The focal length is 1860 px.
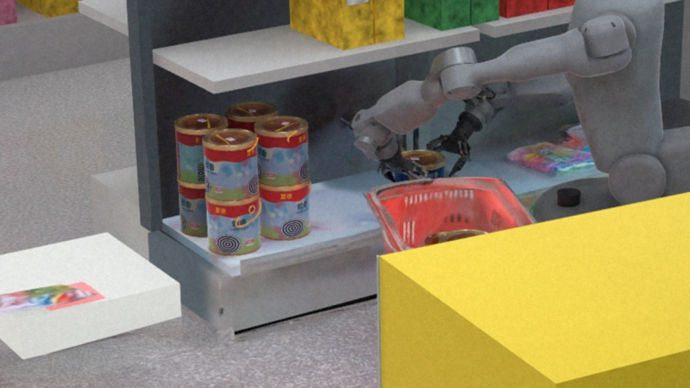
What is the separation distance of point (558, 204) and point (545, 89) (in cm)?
44.9

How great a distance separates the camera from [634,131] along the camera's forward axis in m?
4.52

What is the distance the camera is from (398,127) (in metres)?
4.59

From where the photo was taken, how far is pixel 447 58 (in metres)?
4.39

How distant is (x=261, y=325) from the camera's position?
466.5 cm

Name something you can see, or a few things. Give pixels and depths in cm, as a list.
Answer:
- colourful packet [23,300]: 452.8 cm

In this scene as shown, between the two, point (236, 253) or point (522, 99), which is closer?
point (236, 253)

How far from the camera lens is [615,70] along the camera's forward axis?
4.31 meters

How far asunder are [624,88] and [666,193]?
0.31m

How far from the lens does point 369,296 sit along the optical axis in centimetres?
482.6

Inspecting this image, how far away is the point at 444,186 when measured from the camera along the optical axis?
4756 mm

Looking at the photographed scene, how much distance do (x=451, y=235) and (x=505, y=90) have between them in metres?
0.76

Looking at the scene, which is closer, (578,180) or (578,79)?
(578,79)

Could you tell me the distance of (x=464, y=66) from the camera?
4369 millimetres

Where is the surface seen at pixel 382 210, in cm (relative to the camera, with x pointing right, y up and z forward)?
(9.1, -4.0, 453.6)

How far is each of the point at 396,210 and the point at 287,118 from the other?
1.185 feet

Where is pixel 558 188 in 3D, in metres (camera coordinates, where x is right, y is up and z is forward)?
(0.552, 0.015, 4.823)

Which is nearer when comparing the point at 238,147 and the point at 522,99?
the point at 238,147
